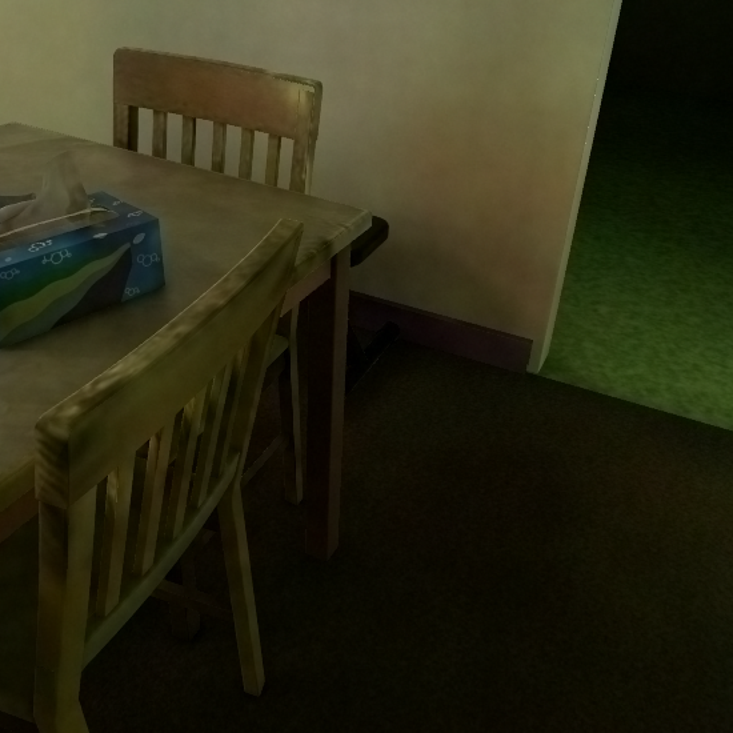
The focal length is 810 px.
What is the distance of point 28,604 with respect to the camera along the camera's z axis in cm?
99.4

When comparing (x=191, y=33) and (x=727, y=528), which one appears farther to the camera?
(x=191, y=33)

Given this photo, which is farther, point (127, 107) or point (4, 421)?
point (127, 107)

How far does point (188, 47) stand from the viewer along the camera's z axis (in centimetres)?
229.5

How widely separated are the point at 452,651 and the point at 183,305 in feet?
2.862

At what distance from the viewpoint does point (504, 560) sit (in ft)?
5.569

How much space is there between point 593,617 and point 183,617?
0.792 metres

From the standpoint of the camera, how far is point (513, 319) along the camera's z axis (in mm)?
2259

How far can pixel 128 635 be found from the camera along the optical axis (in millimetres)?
1503

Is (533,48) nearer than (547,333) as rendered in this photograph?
Yes

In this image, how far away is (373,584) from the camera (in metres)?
1.628

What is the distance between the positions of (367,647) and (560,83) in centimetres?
134.1

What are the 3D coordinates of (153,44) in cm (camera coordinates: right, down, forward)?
(-60.6, -92.0, 234.0)

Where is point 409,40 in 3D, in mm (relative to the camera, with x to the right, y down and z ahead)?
(109, -810, 2008)

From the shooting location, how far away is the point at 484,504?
6.037ft

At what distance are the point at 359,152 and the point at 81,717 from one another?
1666 millimetres

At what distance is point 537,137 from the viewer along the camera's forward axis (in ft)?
6.509

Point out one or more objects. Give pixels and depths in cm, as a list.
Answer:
- chair [129, 520]: 112.0 cm
- blue tissue box [68, 288]: 94.4 cm
